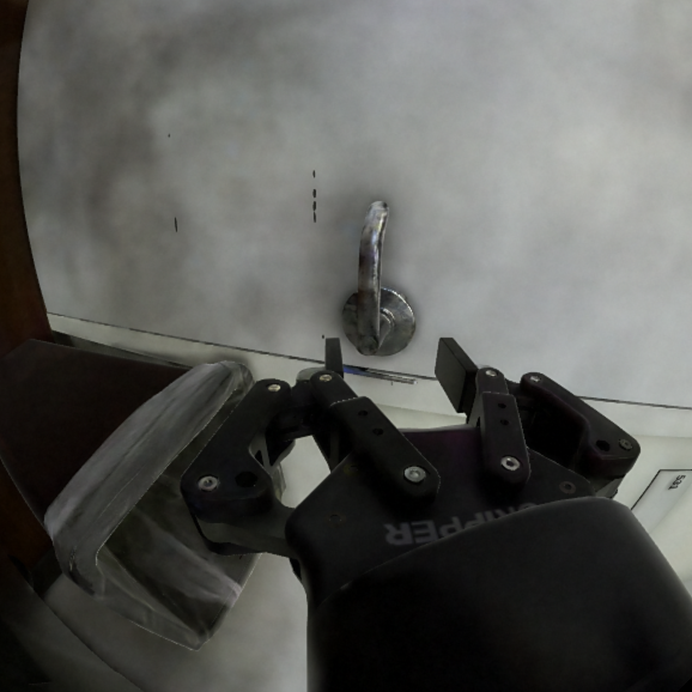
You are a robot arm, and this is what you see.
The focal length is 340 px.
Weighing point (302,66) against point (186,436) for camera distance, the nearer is point (302,66).
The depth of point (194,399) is 393 millimetres.
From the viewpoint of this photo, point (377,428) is 88 millimetres away.
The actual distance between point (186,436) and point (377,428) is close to 343 millimetres.
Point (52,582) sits 546 millimetres from the camera.
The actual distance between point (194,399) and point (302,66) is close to 415 millimetres.
